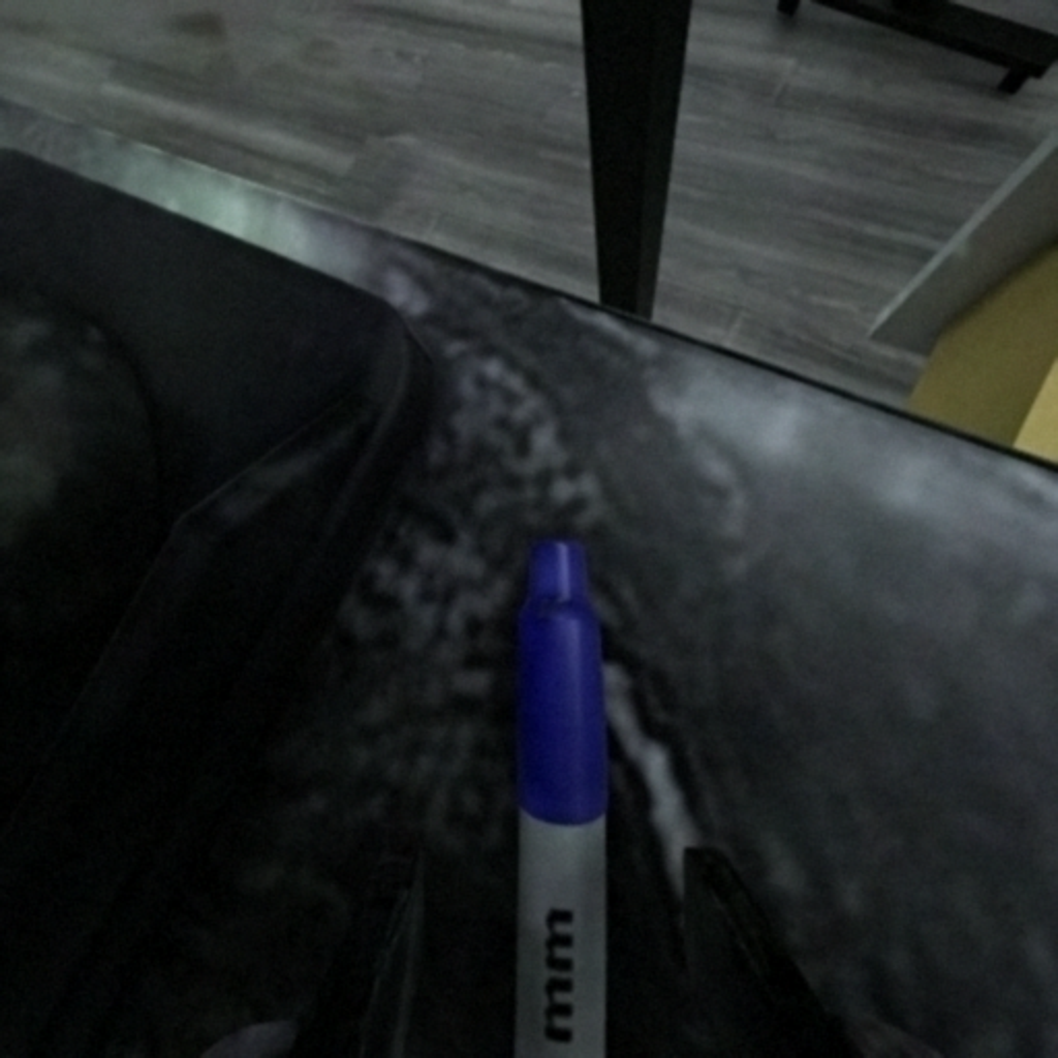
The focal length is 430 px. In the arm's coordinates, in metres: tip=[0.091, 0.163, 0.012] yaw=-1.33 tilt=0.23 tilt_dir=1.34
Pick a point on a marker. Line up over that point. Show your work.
Marker: at (575, 922)
Where the gripper would land: (558, 864)
Error right in the picture ≈ 0.003 m
Error up in the picture ≈ -0.011 m
Picture right, in the arm's axes = (cos(yaw), sin(yaw)) = (cos(-1.33), sin(-1.33)) = (0.238, -0.971)
Picture up, in the arm's axes = (-sin(yaw), cos(yaw)) = (0.971, 0.238)
Move = error right × picture right + error up × picture up = 0.003 × (0.238, -0.971) + (-0.011) × (0.971, 0.238) = (-0.010, -0.006) m
Goal = tip + move = (0.091, 0.163) + (-0.010, -0.006) = (0.081, 0.157) m
Distance to move = √((-0.010)² + (-0.006)²) = 0.012 m
Lined up already (within 0.02 m)? 0.012 < 0.02, so yes
